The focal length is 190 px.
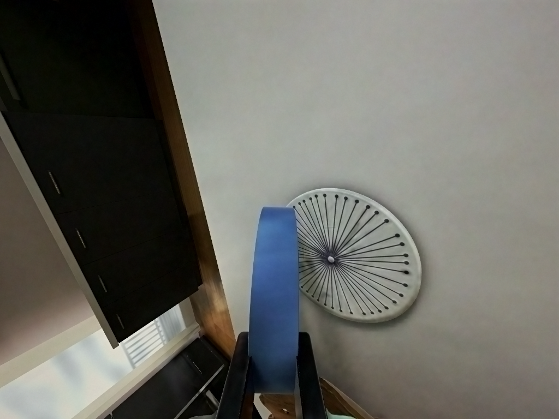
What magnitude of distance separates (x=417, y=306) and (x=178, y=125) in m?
1.913

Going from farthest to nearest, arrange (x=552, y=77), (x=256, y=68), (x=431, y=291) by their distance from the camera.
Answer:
(x=256, y=68) > (x=431, y=291) > (x=552, y=77)

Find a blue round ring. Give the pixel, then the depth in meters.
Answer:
[284, 272], 0.071 meters

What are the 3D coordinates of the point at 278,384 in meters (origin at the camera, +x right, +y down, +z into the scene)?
(-0.001, 0.067, 0.071)

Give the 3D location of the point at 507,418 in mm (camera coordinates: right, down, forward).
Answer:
(129, 118, 105)

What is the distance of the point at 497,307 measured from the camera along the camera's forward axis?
0.305ft

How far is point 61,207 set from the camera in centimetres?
127.9

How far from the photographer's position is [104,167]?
141.8cm

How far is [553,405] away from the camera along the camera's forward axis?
0.091 meters

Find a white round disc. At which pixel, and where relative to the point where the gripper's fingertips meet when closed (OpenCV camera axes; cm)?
(354,233), offset (5.0, -4.5, 3.9)

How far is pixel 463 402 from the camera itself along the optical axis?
0.117 meters

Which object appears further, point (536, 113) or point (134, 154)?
point (134, 154)

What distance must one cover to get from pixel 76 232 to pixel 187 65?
1.851 metres

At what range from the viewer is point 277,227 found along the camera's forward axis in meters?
0.085

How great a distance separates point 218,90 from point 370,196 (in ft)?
0.509

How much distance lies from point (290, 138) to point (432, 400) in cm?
21.0

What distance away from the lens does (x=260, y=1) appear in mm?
118

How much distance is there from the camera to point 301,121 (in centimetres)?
12.6
